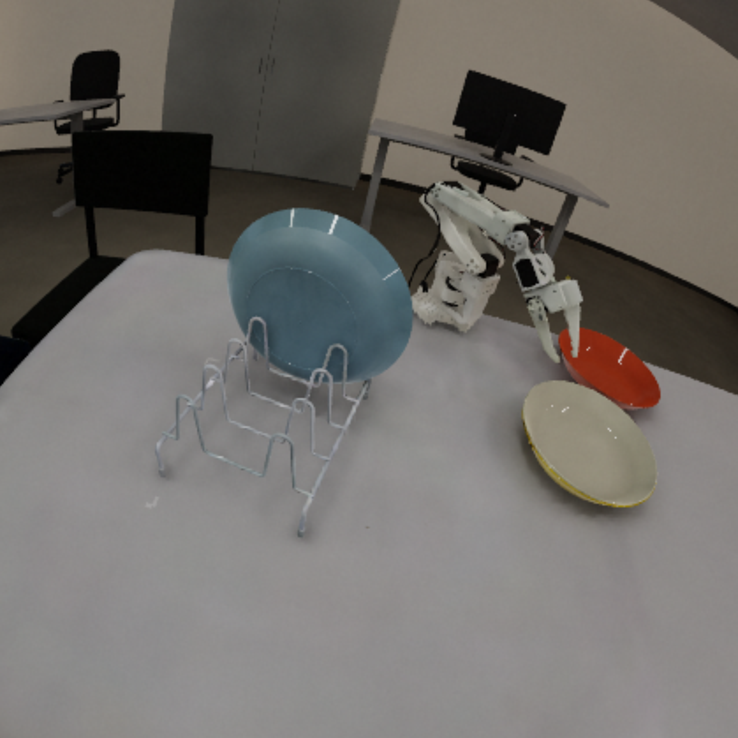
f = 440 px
Relative to the camera, the spot at pixel <113, 693> sits at a depth of 0.22 m.
The actual distance between the spot at pixel <656, 575> and the spot at pixel <74, 476> is close to 0.61 m.
In this photo, of the blue plate at <321, 277> and the cream plate at <624, 467>, the one closer to the camera is the blue plate.
As the crow flies, the blue plate at <321, 277> to the spot at pixel <518, 457> is 0.30 m.
In this image, the depth of the spot at pixel <14, 330> is roughly 0.87 m.
Looking through the camera, the spot at pixel <337, 236> is about 0.36 m away.
